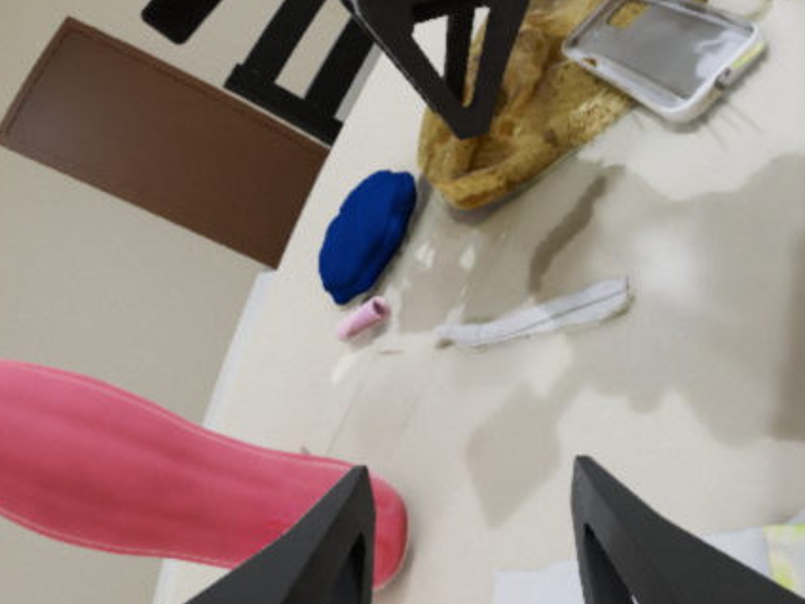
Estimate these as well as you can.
Looking at the image, does the pink bottle at pixel (111, 498) sit to the right of the end effector? True or false? false
Looking at the image, does the blue cloth at pixel (348, 266) sit to the right of the end effector? True or false? false
Looking at the image, does the narrow white strip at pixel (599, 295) sit to the right of the end effector? True or false? true
Looking at the image, does the grey phone case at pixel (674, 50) sit to the right of the end effector? True or false? true
Looking at the image, does point (536, 546) sit to the right of the end effector? True or false? true
Distance the end effector must still advance to come level with the blue cloth at pixel (348, 266)? Answer in a sentence. The forward offset of the blue cloth at pixel (348, 266) from the gripper's fingertips along the gripper's axis is 32.0 cm.
Suppose you drive the end effector forward by 6 cm. Would you still come up short of the pink bottle at pixel (111, 498)? True or false? false
